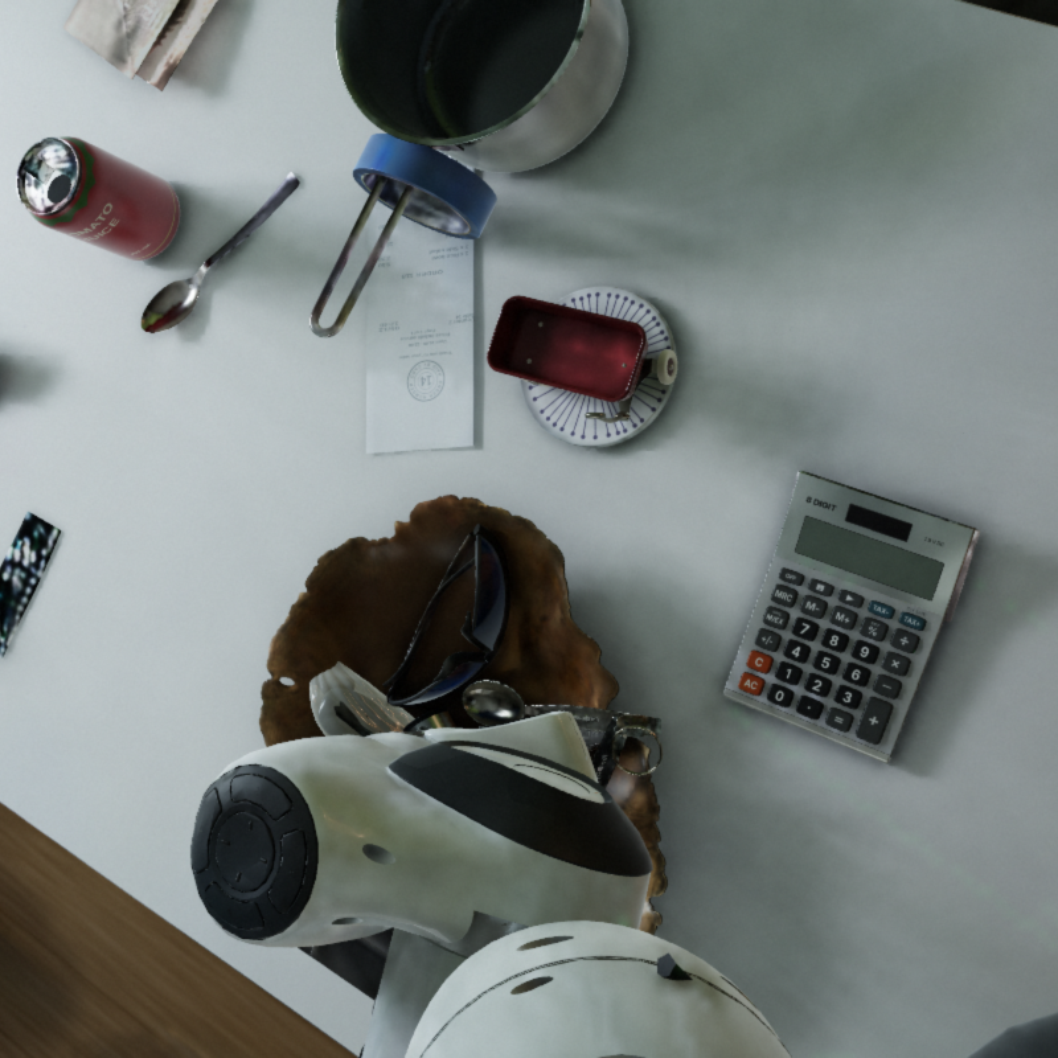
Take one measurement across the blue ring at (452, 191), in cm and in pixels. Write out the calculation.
Actual size ≈ 9.1 cm
Edges: (361, 153), (489, 217)
Size in the image = √((489 - 361)² + (217 - 153)²) = 143 px
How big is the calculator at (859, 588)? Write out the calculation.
Actual size ≈ 14.2 cm
Edges: (811, 732), (890, 500)
Size in the image = √((890 - 811)² + (732 - 500)²) = 245 px
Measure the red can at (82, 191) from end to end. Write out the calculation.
Actual size ≈ 12.7 cm
Edges: (20, 163), (174, 234)
Size in the image = √((174 - 20)² + (234 - 163)²) = 170 px
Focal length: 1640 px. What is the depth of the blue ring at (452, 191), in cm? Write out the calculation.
Distance from the camera = focal length × actual size / size in the image = 1640 × 9.1 / 143 = 104.4 cm
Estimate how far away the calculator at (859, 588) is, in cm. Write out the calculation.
Distance from the camera = focal length × actual size / size in the image = 1640 × 14.2 / 245 = 95.1 cm
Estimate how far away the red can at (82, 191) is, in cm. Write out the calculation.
Distance from the camera = focal length × actual size / size in the image = 1640 × 12.7 / 170 = 122.5 cm
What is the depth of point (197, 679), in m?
1.18
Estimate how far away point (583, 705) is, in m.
1.00
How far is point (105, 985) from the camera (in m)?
2.08
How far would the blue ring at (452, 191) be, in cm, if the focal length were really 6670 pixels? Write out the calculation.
Distance from the camera = focal length × actual size / size in the image = 6670 × 9.1 / 143 = 424.5 cm
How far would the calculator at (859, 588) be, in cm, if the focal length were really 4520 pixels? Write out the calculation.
Distance from the camera = focal length × actual size / size in the image = 4520 × 14.2 / 245 = 262.0 cm
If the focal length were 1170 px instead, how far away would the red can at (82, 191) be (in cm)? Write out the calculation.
Distance from the camera = focal length × actual size / size in the image = 1170 × 12.7 / 170 = 87.4 cm
